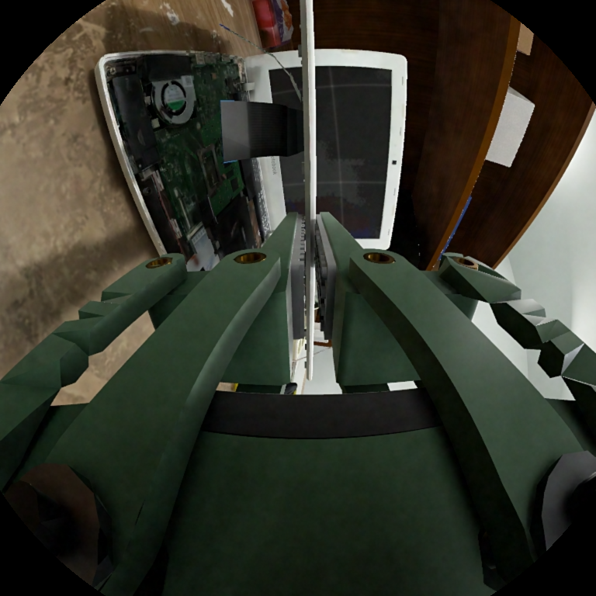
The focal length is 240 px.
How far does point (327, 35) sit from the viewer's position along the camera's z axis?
1.054 feet

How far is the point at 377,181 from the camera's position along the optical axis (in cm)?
30.0

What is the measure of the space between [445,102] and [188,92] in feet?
1.683

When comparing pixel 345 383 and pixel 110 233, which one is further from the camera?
pixel 110 233

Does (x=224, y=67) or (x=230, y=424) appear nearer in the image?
(x=230, y=424)

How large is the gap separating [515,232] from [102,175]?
0.793 meters

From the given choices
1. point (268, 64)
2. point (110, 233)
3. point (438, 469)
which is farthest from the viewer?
point (268, 64)

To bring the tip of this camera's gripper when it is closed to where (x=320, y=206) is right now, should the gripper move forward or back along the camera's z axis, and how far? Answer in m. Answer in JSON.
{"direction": "forward", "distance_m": 0.218}

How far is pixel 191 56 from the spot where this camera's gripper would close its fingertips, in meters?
0.195

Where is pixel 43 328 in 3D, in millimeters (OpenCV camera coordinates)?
(-138, 17, 81)

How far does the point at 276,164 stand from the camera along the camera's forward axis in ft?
0.948

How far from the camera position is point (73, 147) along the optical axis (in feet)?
0.253

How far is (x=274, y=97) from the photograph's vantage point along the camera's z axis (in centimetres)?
22.2

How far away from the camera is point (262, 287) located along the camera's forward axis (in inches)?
1.40

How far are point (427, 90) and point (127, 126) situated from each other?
2.163 ft

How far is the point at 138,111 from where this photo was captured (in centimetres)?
9.9

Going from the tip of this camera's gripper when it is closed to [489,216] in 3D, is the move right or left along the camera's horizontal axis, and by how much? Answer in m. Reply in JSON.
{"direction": "right", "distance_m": 0.616}

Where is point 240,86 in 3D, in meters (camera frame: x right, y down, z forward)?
(-0.065, -0.237, 0.196)

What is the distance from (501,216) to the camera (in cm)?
51.8

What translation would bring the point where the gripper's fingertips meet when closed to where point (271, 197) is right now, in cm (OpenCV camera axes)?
(-4.3, -11.2, 20.9)

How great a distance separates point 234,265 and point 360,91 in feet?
1.001

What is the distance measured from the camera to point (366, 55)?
0.568ft

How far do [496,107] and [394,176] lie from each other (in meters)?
0.197

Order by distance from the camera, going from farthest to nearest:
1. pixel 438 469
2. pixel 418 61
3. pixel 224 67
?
pixel 418 61
pixel 224 67
pixel 438 469

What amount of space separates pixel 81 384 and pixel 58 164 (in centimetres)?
13.2

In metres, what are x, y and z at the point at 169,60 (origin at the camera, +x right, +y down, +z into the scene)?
(-0.094, -0.173, 0.099)

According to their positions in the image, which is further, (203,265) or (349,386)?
(203,265)
